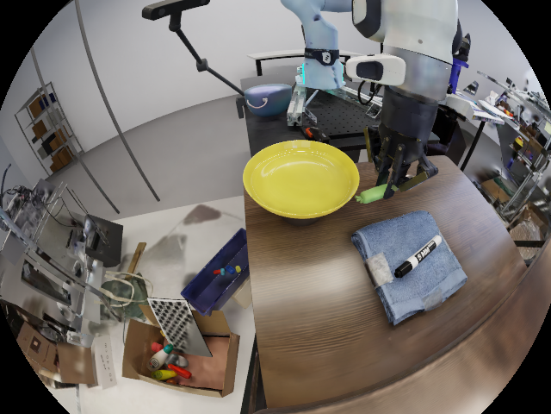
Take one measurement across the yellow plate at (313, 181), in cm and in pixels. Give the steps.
Physical size ≈ 18.4 cm
Edges: (242, 179), (359, 179)
Size in the image = 359 - 242 = 117 px
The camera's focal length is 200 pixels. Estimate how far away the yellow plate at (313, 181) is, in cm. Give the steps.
Distance from the camera = focal length * physical size / size in the image = 200 * 18.4 / 117 = 31.5 cm
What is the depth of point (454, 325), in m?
0.185
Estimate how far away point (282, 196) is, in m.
0.297
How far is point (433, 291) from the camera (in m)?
0.220
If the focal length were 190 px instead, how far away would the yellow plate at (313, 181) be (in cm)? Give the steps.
Distance from the camera = focal length * physical size / size in the image = 190 * 18.4 / 117 = 29.9 cm
